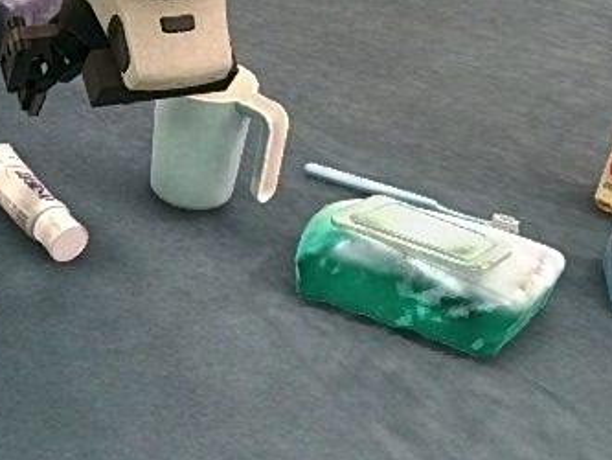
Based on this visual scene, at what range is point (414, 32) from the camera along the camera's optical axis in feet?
4.570

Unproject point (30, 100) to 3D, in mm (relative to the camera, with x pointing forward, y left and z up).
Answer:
(856, 194, 92)

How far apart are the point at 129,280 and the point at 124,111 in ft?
0.890

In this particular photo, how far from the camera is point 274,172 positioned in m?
0.961

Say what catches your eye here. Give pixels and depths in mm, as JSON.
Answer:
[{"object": "white toothpaste tube", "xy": [30, 195], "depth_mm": 899}, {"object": "light blue cup", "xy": [203, 124], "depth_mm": 936}]

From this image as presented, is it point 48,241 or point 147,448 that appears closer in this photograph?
point 147,448

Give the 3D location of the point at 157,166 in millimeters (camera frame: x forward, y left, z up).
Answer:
(976, 119, 51)

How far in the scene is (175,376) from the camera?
80.2cm

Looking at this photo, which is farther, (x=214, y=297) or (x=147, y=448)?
(x=214, y=297)

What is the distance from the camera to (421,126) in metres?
1.192

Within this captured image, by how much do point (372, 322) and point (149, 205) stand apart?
0.211m

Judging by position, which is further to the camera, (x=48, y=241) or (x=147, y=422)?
(x=48, y=241)

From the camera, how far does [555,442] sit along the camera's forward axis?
820 millimetres

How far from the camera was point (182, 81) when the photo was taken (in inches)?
28.23

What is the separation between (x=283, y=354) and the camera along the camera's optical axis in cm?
84.6

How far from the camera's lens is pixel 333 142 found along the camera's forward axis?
3.711ft

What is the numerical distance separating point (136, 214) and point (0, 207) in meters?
0.107

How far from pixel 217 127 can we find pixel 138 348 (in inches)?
8.03
